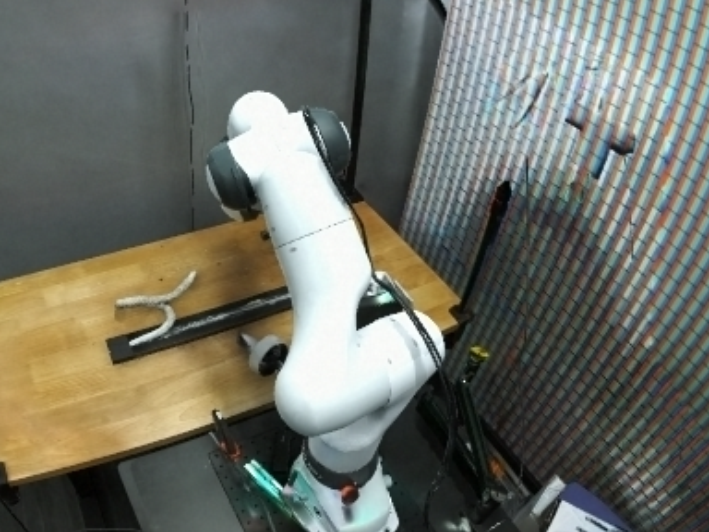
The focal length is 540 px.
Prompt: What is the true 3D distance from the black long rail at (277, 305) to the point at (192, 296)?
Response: 0.7 ft or so.

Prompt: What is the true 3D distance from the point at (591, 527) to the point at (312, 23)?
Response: 5.3 ft or so.

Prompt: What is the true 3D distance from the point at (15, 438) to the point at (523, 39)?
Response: 5.0 ft or so.

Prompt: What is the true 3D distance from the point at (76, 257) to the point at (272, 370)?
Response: 2.6 ft or so.

